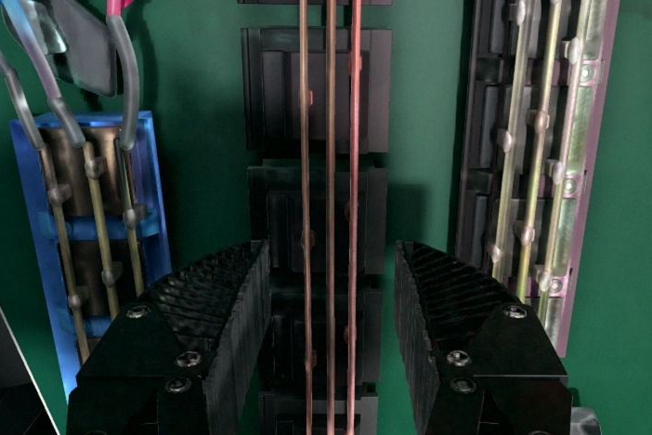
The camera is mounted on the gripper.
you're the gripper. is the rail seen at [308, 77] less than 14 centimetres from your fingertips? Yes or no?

Yes.

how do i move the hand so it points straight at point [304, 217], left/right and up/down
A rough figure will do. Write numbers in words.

One centimetre to the left, one centimetre up.

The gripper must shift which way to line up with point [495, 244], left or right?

Right.

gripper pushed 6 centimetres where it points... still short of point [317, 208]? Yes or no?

No.

